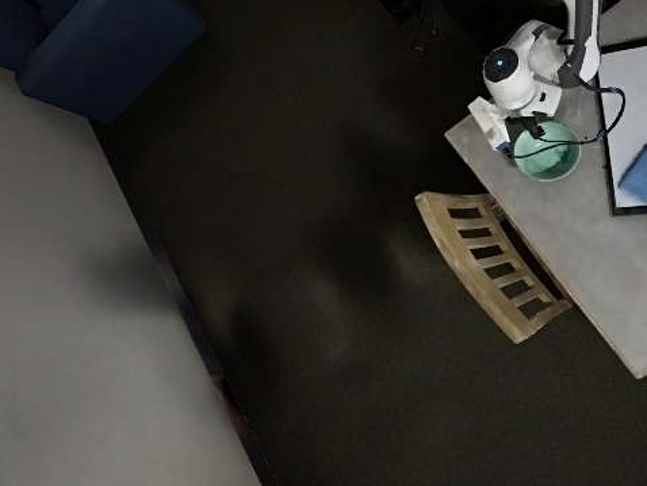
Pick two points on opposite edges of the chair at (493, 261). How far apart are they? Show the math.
True span ≈ 42.1 cm
Opposite edges: (439, 192), (543, 324)
Span in the image = √((543 − 439)² + (324 − 192)²) = 168 px
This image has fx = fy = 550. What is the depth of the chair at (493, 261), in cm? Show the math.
Depth = focal length × true span / span in the image = 550 × 42.1 / 168 = 137.8 cm
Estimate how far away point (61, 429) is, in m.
1.763
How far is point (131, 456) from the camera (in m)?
1.909
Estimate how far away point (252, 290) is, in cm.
263.9
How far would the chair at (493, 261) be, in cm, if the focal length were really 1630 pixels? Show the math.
Depth = focal length × true span / span in the image = 1630 × 42.1 / 168 = 408.5 cm
